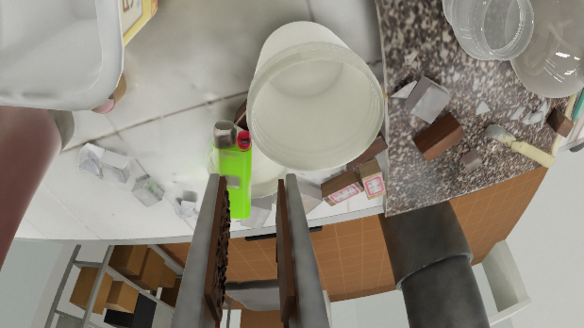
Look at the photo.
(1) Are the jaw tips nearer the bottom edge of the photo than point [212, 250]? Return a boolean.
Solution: false
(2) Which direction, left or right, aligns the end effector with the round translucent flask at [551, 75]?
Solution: right
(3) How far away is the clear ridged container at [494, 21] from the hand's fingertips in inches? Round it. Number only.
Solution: 6
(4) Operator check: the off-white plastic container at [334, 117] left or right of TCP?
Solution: right
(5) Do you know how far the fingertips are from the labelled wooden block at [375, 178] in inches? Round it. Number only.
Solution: 5
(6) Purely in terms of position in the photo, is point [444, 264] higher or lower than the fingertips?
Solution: lower
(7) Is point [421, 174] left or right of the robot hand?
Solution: right
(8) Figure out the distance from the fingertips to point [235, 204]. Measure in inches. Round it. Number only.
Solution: 3
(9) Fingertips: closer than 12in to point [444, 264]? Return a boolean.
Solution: false
